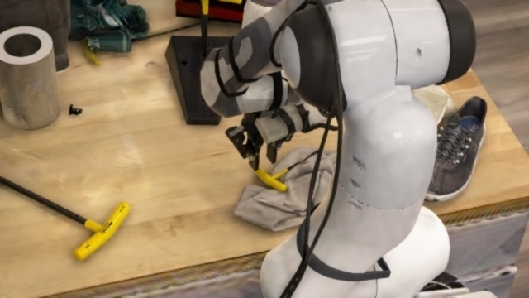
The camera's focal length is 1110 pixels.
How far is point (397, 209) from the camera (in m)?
1.241
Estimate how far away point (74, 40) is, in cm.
211.2
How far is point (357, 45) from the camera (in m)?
1.166
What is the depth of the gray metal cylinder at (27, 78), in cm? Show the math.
True span ≈ 18.2 cm
Edges: (21, 26), (33, 130)
Apparent span = √((33 - 21)² + (130 - 26)²) = 105 px
Depth = focal length × true span / apparent span = 1110 × 18.2 / 105 = 192.4 cm
